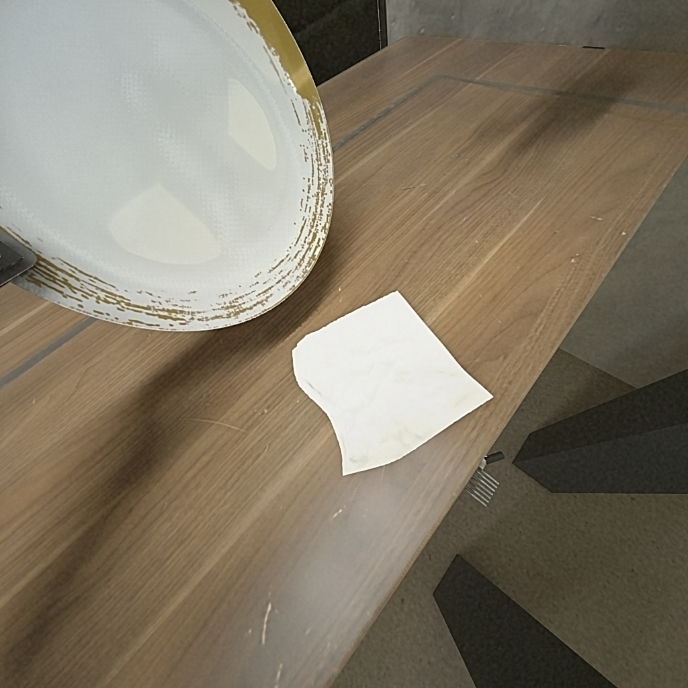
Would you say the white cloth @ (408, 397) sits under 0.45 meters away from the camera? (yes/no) yes
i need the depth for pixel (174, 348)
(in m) 0.320
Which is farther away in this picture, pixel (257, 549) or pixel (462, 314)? pixel (462, 314)
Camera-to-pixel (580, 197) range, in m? 0.352
